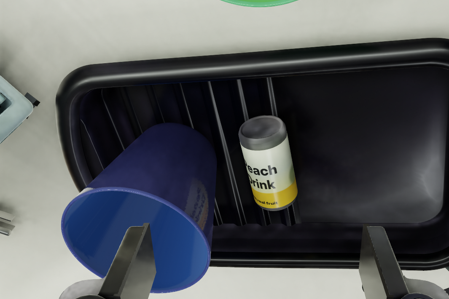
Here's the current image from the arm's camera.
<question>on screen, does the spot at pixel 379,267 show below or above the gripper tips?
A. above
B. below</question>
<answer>B. below</answer>
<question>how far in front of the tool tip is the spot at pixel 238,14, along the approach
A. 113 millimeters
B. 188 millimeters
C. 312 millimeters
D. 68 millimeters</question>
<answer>A. 113 millimeters</answer>
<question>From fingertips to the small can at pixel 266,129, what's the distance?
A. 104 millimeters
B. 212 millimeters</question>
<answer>A. 104 millimeters</answer>
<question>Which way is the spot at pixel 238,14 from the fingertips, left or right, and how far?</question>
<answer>left: 12 millimeters</answer>
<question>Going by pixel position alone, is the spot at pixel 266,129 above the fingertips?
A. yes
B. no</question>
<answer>A. yes</answer>
